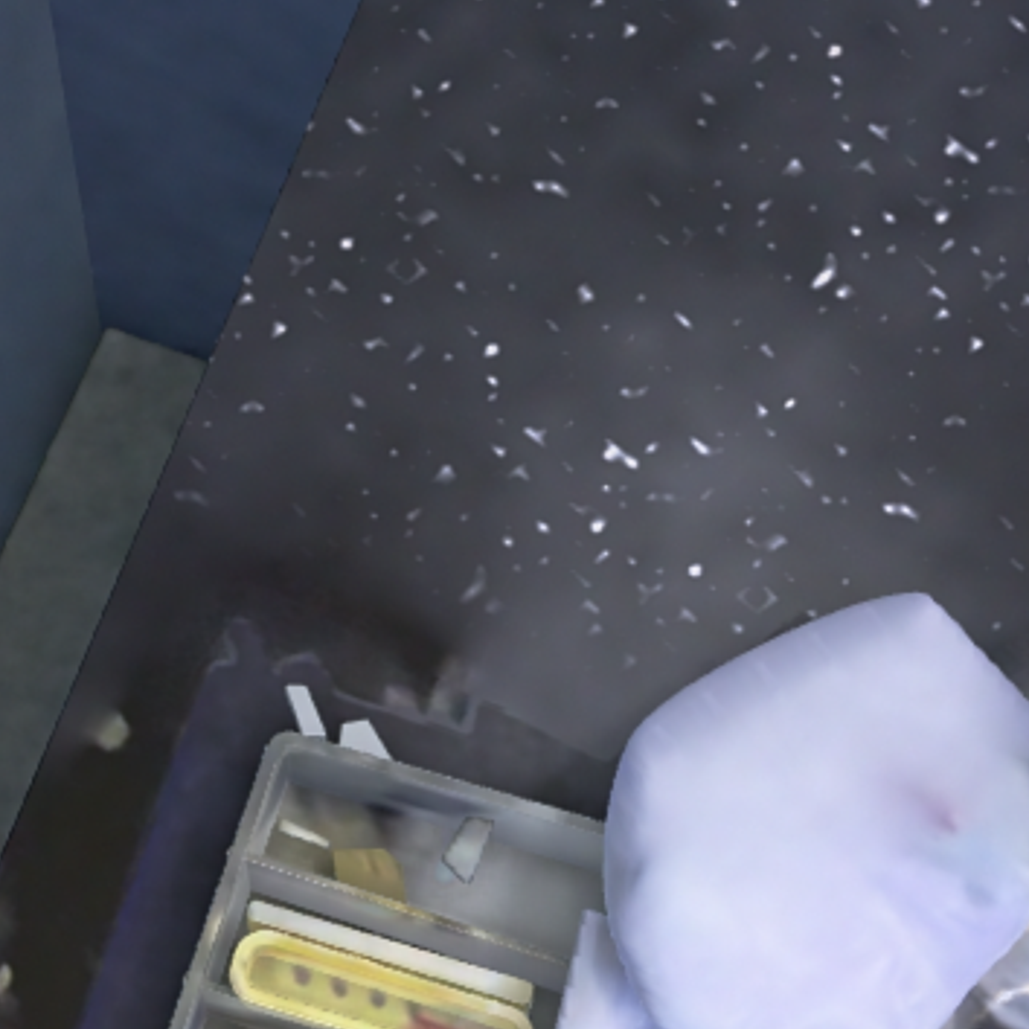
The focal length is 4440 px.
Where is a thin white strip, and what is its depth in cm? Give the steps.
Position in the image: (443, 966)
Edges: (247, 913), (531, 999)
Apparent span = sqrt((531 - 247)^2 + (999 - 913)^2) = 297 px
Real span: about 7.7 cm
Distance from the camera = focal length * real span / apparent span = 4440 * 7.7 / 297 = 115.1 cm
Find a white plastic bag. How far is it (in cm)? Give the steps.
Position in the image: (789, 1013)
Edges: (604, 833), (941, 1026)
Apparent span = sqrt((941 - 604)^2 + (1026 - 833)^2) = 388 px
Real span: about 10.0 cm
Distance from the camera = focal length * real span / apparent span = 4440 * 10.0 / 388 = 114.4 cm
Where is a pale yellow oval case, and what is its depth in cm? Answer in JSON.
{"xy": [286, 983], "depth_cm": 115.5}
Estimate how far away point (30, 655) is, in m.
1.955
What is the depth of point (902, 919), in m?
1.122
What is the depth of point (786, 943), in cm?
111.1
